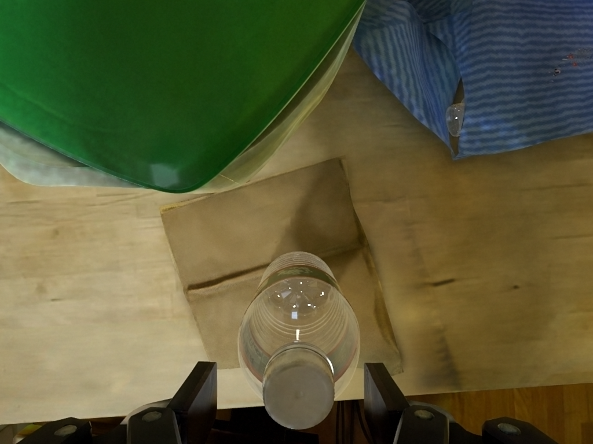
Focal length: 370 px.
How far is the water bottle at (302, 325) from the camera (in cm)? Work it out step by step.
Real size ≈ 5.8 cm
Edge pixels: (239, 326), (358, 325)
Apparent size = √((358 - 239)² + (326 - 325)²) = 119 px
Depth = focal length × real size / apparent size = 370 × 5.8 / 119 = 18.0 cm
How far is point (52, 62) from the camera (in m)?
0.11
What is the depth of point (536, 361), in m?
0.34
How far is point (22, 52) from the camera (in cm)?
11.0
